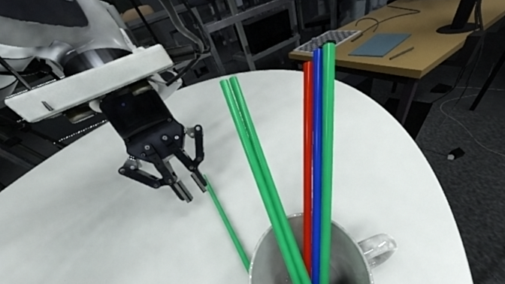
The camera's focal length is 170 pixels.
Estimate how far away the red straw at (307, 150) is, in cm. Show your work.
Physical span ≈ 18.6 cm
Endpoints: (307, 273), (308, 61)
Apparent span = √((308 − 307)² + (273 − 61)²) = 212 px
Depth = focal length × physical span / apparent span = 170 × 18.6 / 212 = 14.9 cm
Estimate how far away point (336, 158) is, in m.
0.318
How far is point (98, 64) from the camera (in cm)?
20.5
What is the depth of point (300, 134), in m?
0.393
